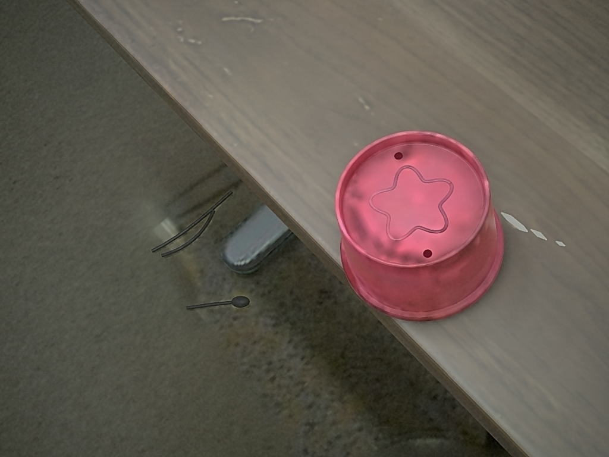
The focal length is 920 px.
Find the distance between the pink round container at (411, 266) and the camera. Roughly is fine. Say it as you would aloud. thirty-four centimetres
closer to camera: pixel (3, 313) or pixel (558, 68)? pixel (558, 68)
What distance is pixel (344, 131) from the camera at? Roughly is fine. Say it as you would aloud. forty-two centimetres
